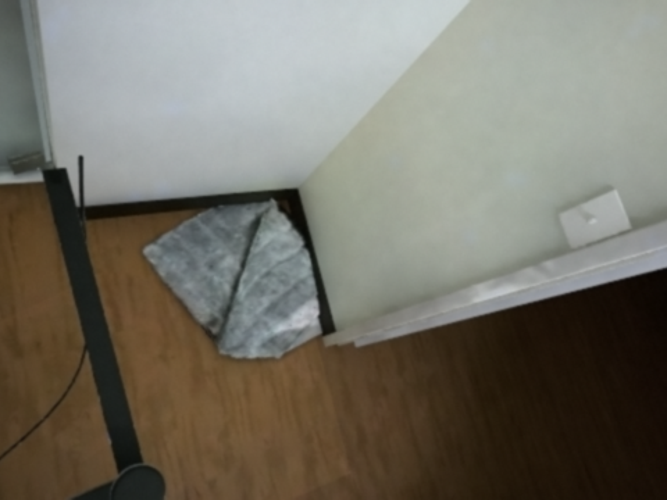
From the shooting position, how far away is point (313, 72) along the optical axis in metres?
1.103

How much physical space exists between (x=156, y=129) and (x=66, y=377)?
0.797 meters

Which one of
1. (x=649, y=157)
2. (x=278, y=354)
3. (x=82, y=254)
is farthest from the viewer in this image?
(x=278, y=354)

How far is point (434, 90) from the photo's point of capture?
3.702 feet

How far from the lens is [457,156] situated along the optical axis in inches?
43.00

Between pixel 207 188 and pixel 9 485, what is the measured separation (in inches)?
39.57

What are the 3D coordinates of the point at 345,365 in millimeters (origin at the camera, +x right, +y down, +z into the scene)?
(46, 447, 1807)

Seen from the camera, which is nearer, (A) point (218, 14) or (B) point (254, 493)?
(A) point (218, 14)

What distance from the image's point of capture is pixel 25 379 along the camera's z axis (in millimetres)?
1350

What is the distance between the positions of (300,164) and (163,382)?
0.845m

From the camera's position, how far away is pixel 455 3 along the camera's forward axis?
39.21 inches

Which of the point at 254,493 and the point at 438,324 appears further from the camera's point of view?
the point at 254,493

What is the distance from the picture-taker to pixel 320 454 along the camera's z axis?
1.661 m

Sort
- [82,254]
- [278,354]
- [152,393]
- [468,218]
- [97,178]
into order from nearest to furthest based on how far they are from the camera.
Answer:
[82,254]
[468,218]
[97,178]
[152,393]
[278,354]

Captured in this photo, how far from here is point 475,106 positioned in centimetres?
102.7

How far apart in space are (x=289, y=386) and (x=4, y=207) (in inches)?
42.70

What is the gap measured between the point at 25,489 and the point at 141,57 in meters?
1.180

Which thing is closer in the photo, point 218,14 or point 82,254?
point 82,254

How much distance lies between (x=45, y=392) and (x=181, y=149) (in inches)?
31.77

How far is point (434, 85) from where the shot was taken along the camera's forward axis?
112.6 cm

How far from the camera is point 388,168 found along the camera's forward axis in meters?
1.323

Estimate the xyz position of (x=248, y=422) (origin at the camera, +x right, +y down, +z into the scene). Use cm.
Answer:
(-28.8, 58.3, 158.5)

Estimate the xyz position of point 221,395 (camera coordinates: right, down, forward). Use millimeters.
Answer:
(-374, 486, 1574)
